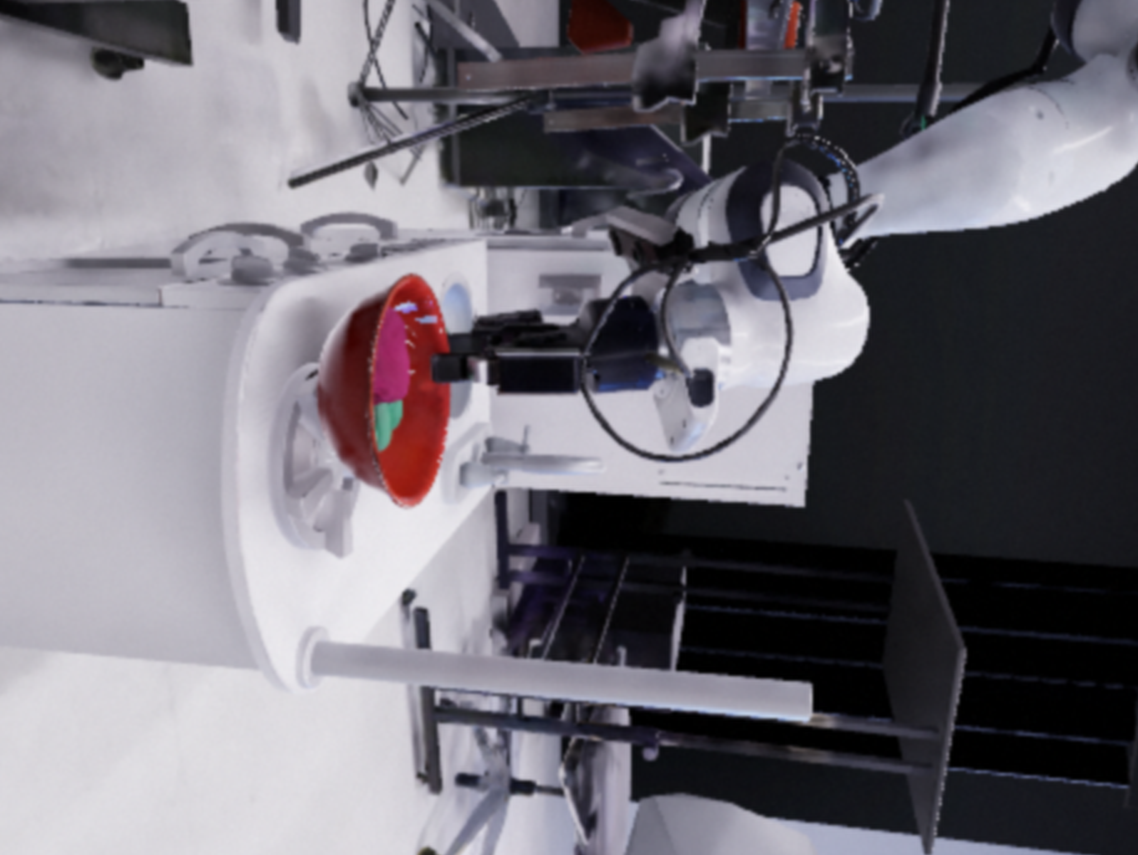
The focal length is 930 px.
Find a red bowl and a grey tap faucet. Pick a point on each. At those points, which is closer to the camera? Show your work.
Red bowl: at (351, 369), depth: about 57.2 cm
Grey tap faucet: at (518, 461), depth: about 101.1 cm
Comparison: 57.2 < 101.1
Closer: red bowl
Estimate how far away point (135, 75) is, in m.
1.112
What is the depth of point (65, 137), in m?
1.006
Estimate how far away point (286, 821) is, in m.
1.611
